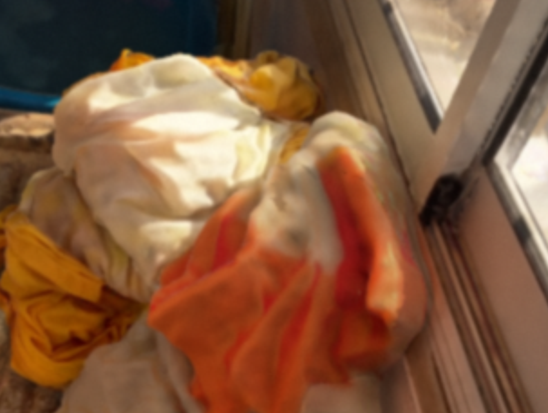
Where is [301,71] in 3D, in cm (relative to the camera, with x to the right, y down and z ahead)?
(2.6, -13.2, 70.4)

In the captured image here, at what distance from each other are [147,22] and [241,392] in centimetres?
86.2

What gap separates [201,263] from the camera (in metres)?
0.463

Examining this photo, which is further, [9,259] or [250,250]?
[9,259]

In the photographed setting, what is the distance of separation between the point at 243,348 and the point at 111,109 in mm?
207

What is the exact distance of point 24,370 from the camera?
0.541 metres

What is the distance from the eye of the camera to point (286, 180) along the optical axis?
0.486m

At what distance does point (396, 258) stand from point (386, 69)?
22.7cm

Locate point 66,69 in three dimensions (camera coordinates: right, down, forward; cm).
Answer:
(-30.1, -19.7, 102.0)

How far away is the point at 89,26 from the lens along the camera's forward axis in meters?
1.127

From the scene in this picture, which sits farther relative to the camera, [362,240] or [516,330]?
[362,240]

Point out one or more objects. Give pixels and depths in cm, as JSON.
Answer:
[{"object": "mustard cloth", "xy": [78, 307], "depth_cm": 53.4}]

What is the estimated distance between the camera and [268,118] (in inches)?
25.10

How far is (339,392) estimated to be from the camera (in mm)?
459

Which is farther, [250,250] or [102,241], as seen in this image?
[102,241]

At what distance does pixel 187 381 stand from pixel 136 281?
9.6cm

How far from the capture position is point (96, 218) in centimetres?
51.5

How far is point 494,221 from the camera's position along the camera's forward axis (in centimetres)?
46.2
